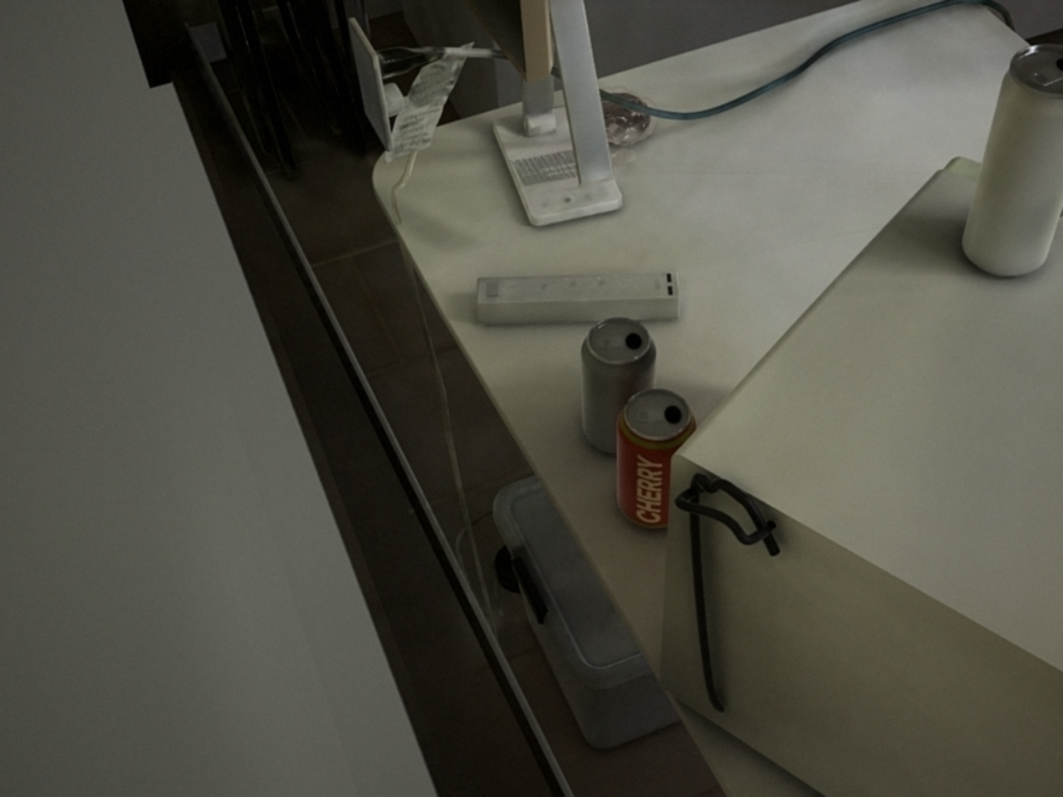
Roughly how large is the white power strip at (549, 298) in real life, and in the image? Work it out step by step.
Actual size ≈ 19.9 cm
Opposite edges: (476, 300), (679, 295)
Size in the image = √((679 - 476)² + (300 - 295)²) = 203 px
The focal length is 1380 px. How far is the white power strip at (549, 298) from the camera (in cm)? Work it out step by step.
Distance = focal length · actual size / size in the image = 1380 · 19.9 / 203 = 135.3 cm
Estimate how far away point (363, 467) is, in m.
2.219
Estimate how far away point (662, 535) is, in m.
1.203
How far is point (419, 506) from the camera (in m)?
2.066
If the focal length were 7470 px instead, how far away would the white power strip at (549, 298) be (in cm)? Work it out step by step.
Distance = focal length · actual size / size in the image = 7470 · 19.9 / 203 = 732.3 cm
